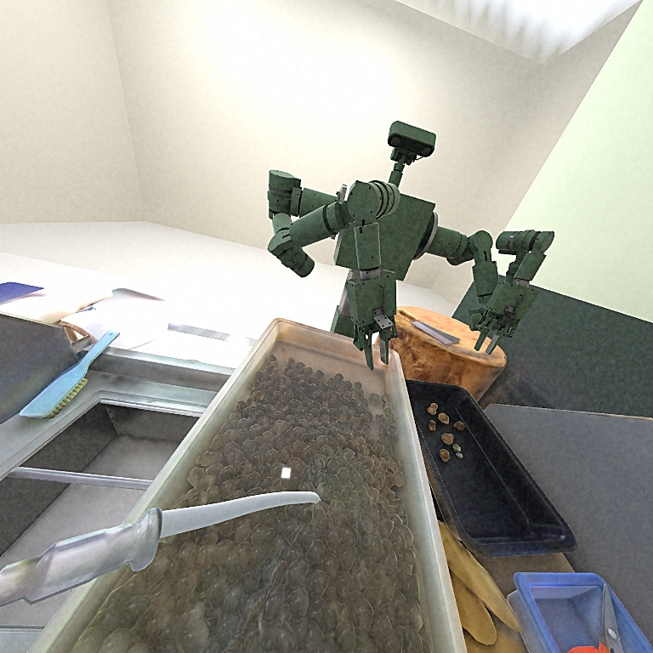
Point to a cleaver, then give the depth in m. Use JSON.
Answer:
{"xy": [433, 331], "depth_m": 1.126}

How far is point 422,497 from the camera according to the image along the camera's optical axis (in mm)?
322

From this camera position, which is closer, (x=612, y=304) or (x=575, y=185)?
(x=612, y=304)

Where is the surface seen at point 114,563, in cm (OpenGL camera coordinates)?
(-13.4, -15.0, -12.3)

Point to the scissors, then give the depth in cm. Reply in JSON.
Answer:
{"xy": [610, 626], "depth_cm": 27.8}

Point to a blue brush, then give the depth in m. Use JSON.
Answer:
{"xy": [59, 396], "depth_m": 0.428}

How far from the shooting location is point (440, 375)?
1.01m

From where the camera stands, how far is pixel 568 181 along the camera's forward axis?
42.93 inches

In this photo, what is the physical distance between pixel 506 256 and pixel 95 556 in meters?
1.97

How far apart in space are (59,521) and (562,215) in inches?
87.61

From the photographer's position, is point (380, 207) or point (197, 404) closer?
point (380, 207)

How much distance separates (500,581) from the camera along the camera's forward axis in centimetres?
32.8

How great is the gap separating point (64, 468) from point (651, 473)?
43.42 inches

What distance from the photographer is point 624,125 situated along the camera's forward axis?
918 millimetres

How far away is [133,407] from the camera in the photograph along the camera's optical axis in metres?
0.48

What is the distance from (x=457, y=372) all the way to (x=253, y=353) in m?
0.99

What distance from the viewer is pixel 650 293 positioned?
758mm

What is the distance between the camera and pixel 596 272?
91.4 centimetres

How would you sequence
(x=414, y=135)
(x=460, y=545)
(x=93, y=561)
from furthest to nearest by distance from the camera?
(x=414, y=135), (x=460, y=545), (x=93, y=561)

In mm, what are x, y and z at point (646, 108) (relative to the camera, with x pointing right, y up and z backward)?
(1412, 962, -861)
